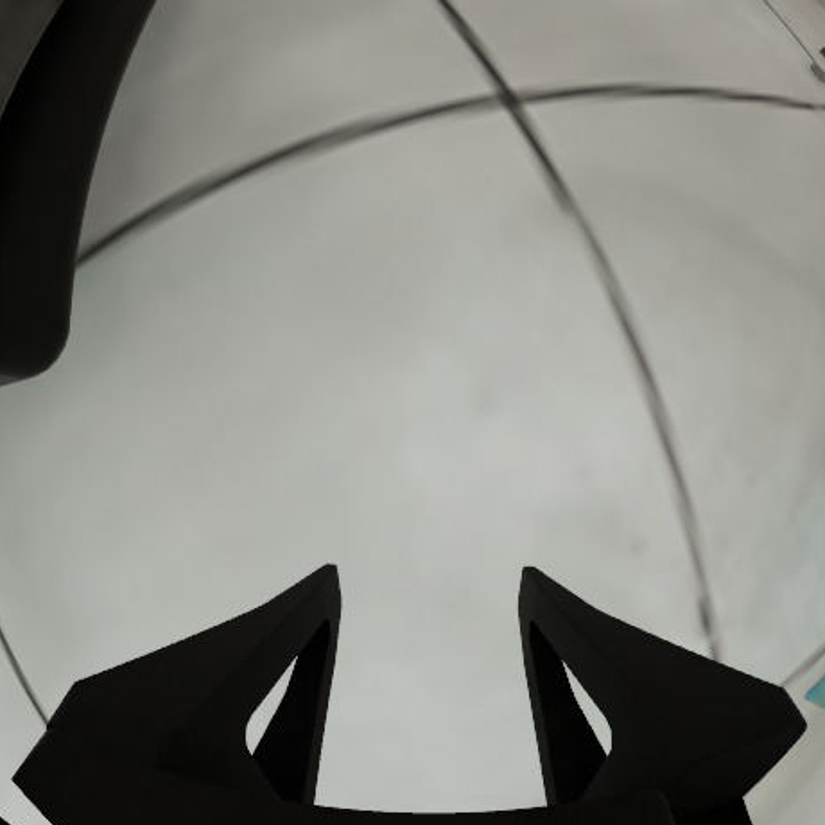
To get point (117, 78) straight ahead of the gripper, up or down in its camera view? -> Up
How far would the fingers have to move in a straight line to touch point (33, 291)? -> ~18.6 cm
Work out how far left or right point (117, 78) is from the claw. -> Left by 17.4 cm
Robot self-check: advance 5 cm in gripper direction; still short of point (117, 78)? Return a boolean. -> True
